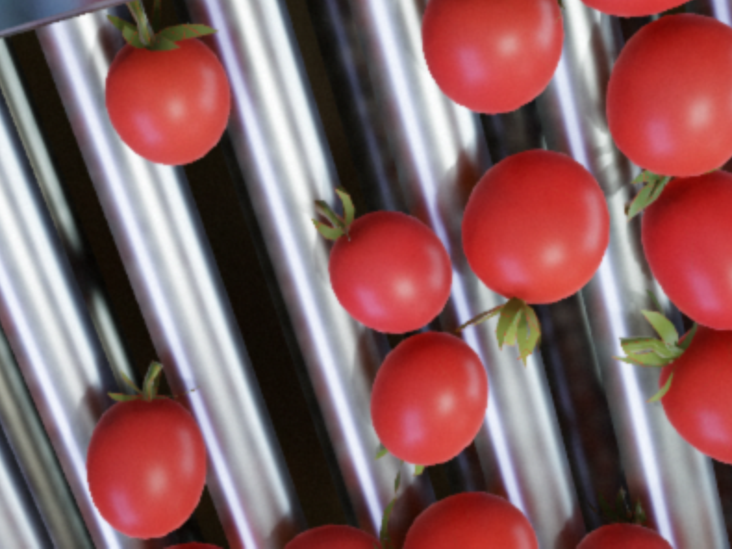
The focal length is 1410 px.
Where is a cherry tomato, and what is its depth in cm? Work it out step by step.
Position in the image: (412, 388)
Endpoints: (429, 332), (429, 465)
Apparent span = 465 - 332 = 133 px
True span ~ 2.8 cm
Depth = focal length * true span / apparent span = 1410 * 2.8 / 133 = 29.7 cm
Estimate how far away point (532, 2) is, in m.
0.251
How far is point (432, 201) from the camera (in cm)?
28.8
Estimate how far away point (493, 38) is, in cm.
25.0
